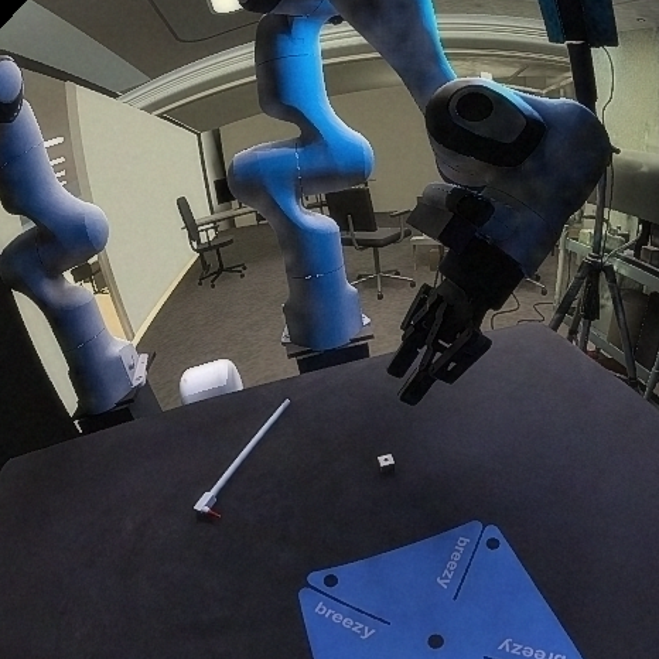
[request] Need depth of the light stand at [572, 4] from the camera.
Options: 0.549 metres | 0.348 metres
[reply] 0.348 metres
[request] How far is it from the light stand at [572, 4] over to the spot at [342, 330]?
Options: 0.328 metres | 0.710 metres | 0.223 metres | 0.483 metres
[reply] 0.710 metres
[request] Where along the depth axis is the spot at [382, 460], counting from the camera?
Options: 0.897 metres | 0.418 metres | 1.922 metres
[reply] 0.418 metres
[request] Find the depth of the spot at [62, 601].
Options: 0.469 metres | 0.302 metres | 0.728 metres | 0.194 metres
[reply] 0.302 metres
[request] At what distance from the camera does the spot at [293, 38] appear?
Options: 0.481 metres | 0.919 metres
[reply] 0.481 metres
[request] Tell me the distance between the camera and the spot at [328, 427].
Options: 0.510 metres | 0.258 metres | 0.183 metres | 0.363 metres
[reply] 0.510 metres
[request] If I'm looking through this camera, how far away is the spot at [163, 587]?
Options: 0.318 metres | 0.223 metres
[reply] 0.318 metres
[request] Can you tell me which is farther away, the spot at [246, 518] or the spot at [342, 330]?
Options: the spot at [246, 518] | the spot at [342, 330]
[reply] the spot at [342, 330]
